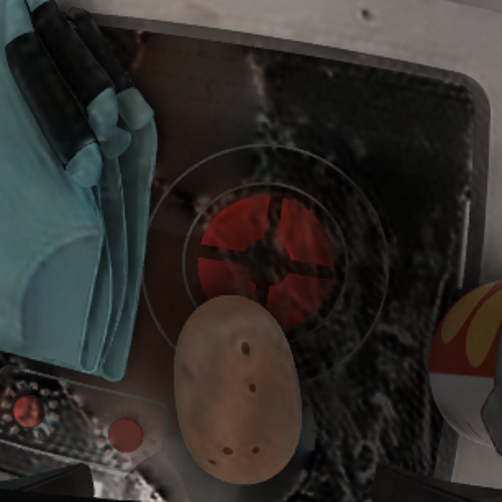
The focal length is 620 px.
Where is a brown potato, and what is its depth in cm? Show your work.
Pixel: (225, 358)
Edges: (237, 295), (237, 483)
Size in the image = 483 - 295 = 188 px
Physical size ≈ 6.1 cm
Distance = focal length * physical size / size in the image = 620 * 6.1 / 188 = 20.1 cm
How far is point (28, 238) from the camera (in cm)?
21.2
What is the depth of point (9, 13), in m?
0.220
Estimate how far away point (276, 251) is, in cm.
22.4
